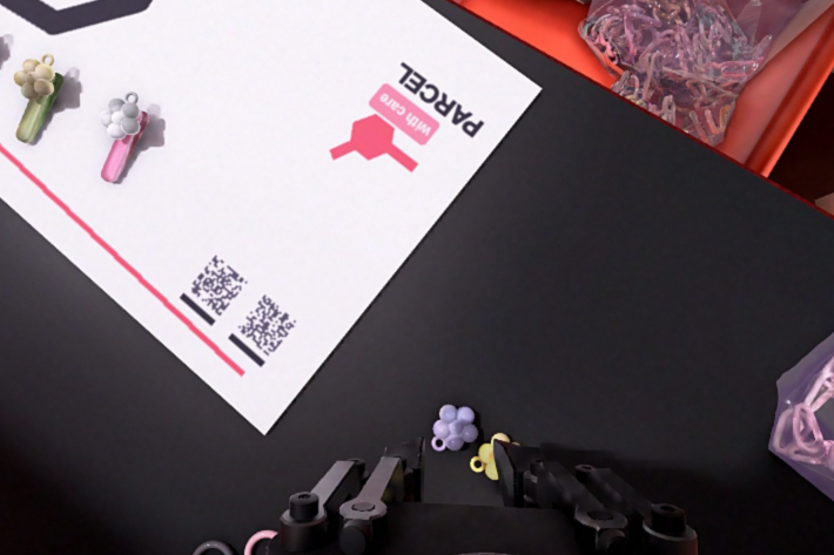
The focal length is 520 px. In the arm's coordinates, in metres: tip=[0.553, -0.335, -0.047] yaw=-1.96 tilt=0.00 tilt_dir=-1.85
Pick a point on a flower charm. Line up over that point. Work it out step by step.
Flower charm: pixel (459, 421)
Where the gripper would land: (455, 422)
Gap right in the picture ≈ 0.003 m
Gap up in the picture ≈ 0.001 m
Picture right, in the arm's axes = (cos(yaw), sin(yaw)) = (cos(-1.96), sin(-1.96)) = (-0.379, -0.925)
Picture up, in the arm's axes = (-sin(yaw), cos(yaw)) = (0.925, -0.379)
Move = gap right × picture right + gap up × picture up = 0.003 × (-0.379, -0.925) + 0.001 × (0.925, -0.379) = (0.000, -0.003) m
Goal = tip + move = (0.553, -0.335) + (0.000, -0.003) = (0.553, -0.338) m
Distance to move = √(0.000² + (-0.003)²) = 0.003 m
Lined up before the move (within 0.02 m)? 0.003 < 0.02, so yes
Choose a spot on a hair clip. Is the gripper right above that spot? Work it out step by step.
Hair clip: pixel (116, 166)
Where the gripper would land: (455, 422)
Gap right in the picture ≈ -0.186 m
Gap up in the picture ≈ 0.135 m
Picture right, in the arm's axes = (cos(yaw), sin(yaw)) = (cos(-1.96), sin(-1.96)) = (-0.379, -0.925)
Picture up, in the arm's axes = (-sin(yaw), cos(yaw)) = (0.925, -0.379)
Move = gap right × picture right + gap up × picture up = -0.186 × (-0.379, -0.925) + 0.135 × (0.925, -0.379) = (0.195, 0.121) m
Goal = tip + move = (0.553, -0.335) + (0.195, 0.121) = (0.748, -0.214) m
Distance to move = √(0.195² + 0.121²) = 0.229 m
Lined up (within 0.02 m)? 0.229 ≥ 0.02, so no
